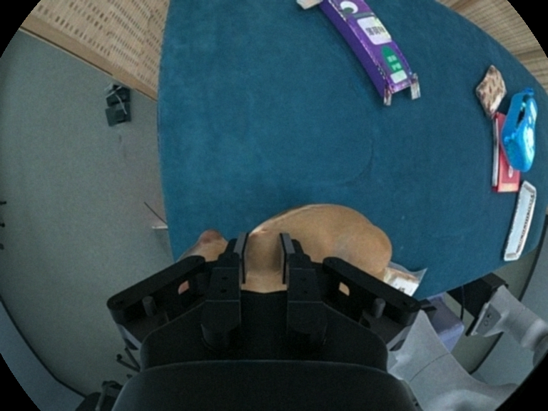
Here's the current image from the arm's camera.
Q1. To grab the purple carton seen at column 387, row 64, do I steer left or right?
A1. Right

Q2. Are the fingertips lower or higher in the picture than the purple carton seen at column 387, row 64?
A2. Lower

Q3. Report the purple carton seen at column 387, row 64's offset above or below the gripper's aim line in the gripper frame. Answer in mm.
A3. Up: 216 millimetres

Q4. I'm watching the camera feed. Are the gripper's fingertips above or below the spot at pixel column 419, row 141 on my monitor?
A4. Below

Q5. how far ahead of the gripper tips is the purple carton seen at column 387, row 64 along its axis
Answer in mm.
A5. 136 millimetres

